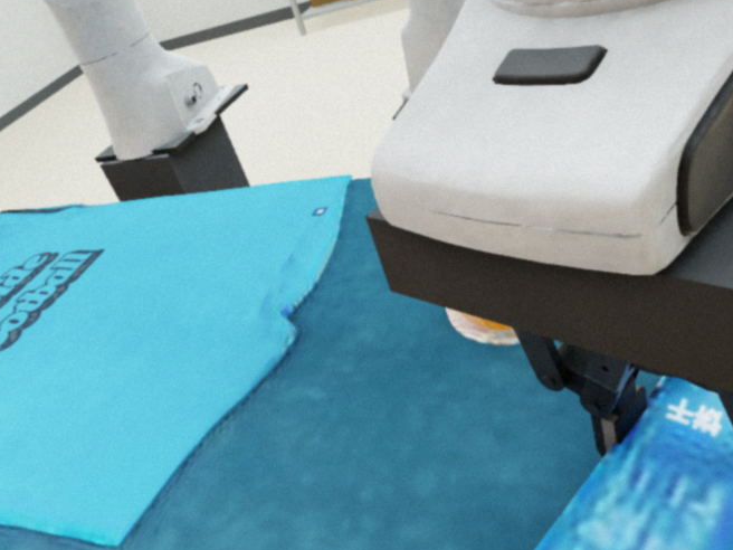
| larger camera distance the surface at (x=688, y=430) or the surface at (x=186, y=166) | the surface at (x=186, y=166) |
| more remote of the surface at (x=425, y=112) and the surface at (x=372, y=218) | the surface at (x=372, y=218) |
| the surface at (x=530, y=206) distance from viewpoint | 13 centimetres |
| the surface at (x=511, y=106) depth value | 14 centimetres |
